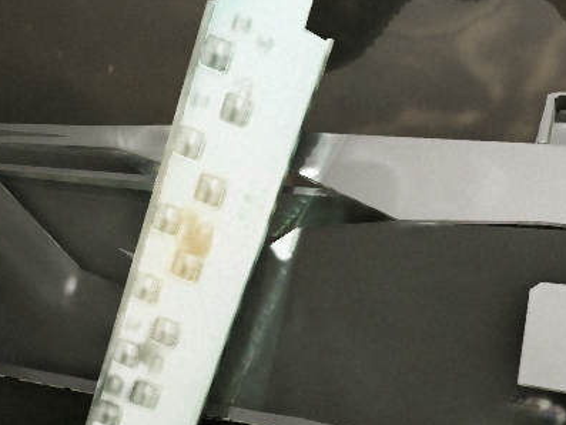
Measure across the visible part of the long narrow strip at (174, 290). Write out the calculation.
Real size ≈ 3.8 cm
Endpoints: (128, 275), (239, 312)
Size in the image = √((239 − 128)² + (312 − 275)²) = 117 px
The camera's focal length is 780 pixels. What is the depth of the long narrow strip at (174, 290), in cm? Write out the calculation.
Distance = focal length × real size / size in the image = 780 × 3.8 / 117 = 25.3 cm
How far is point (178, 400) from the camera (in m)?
0.26
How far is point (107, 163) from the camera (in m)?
0.26
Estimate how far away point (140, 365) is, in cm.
25.8
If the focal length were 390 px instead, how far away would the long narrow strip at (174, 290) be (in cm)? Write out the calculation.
Distance = focal length × real size / size in the image = 390 × 3.8 / 117 = 12.7 cm
